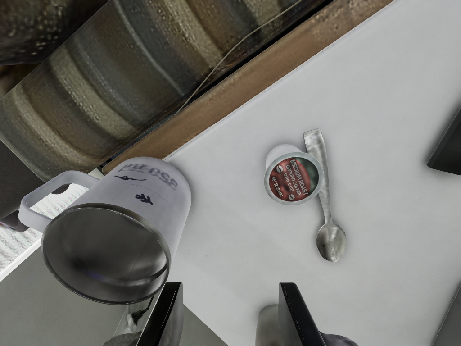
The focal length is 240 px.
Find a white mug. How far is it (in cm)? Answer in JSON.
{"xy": [144, 200], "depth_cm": 17.1}
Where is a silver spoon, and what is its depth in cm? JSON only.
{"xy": [334, 248], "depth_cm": 27.8}
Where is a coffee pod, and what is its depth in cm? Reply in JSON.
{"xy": [286, 172], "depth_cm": 19.5}
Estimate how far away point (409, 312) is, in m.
0.322
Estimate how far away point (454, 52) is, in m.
0.198
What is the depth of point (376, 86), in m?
0.210
